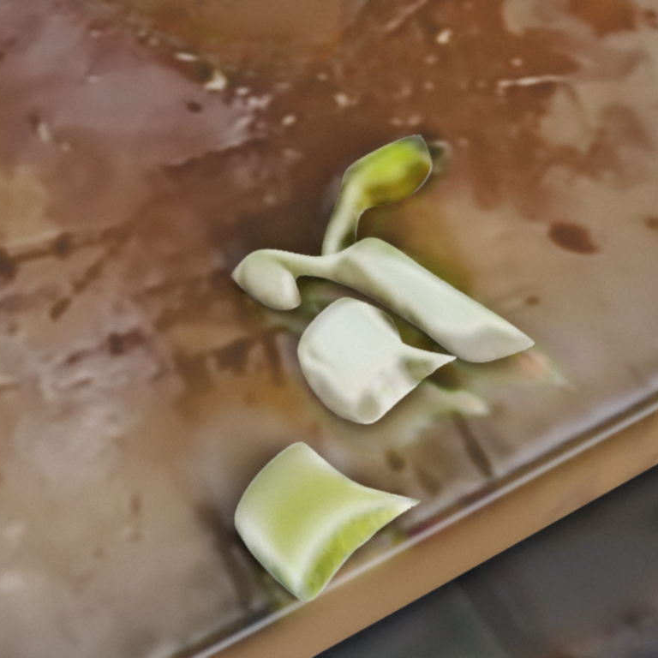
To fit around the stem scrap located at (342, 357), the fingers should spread 25 mm.
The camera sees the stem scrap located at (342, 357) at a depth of 497 mm.
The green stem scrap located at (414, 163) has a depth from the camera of 535 mm.
